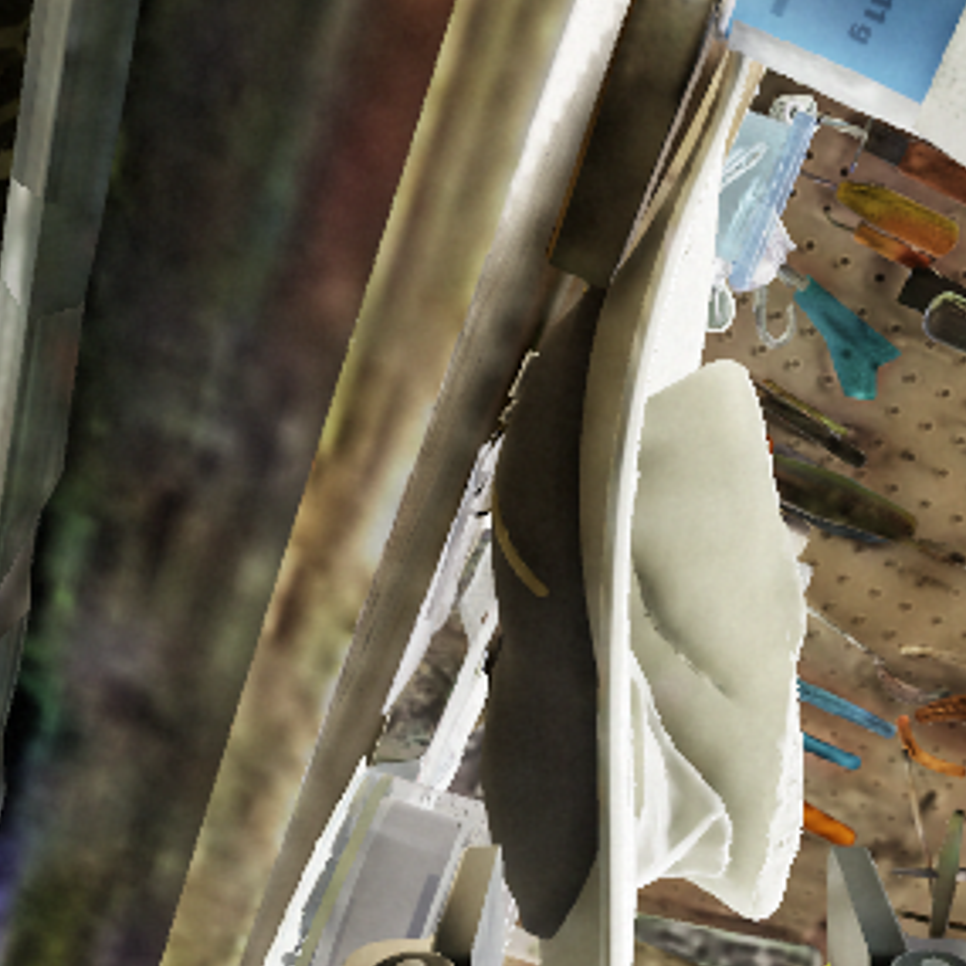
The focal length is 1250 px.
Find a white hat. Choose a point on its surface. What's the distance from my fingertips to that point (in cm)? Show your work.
Where the fingertips would meet: at (665, 888), depth: about 21.7 cm
White hat: at (638, 557), depth: about 36.3 cm
Ahead = object depth - fingertip depth = 36.3 - 21.7 = 14.6 cm
Right of the fingertips: about -0.5 cm
Down from the fingertips: about -6.2 cm
Straight-line distance = sqrt(ahead^2 + right^2 + down^2) = sqrt(14.6^2 + (-0.5)^2 + (-6.2)^2) = 15.9 cm
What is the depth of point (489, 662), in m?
0.997
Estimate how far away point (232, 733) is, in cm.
28.7
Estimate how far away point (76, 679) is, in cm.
29.9
